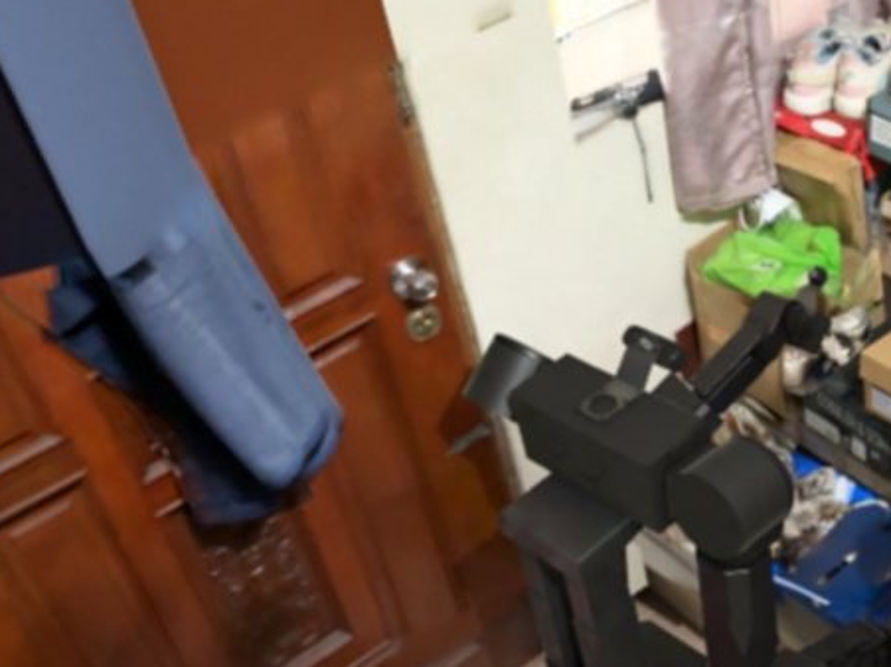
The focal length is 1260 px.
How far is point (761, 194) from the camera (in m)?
2.33
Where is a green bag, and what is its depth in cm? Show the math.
Location: (771, 265)
Edges: (713, 254), (841, 260)
Apparent span = √((841 − 713)² + (260 − 254)²) = 128 px
Real span ≈ 23.6 cm
Depth = focal length × real span / apparent span = 1260 × 23.6 / 128 = 232.3 cm
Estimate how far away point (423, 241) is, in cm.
201.2
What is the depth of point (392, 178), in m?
1.93
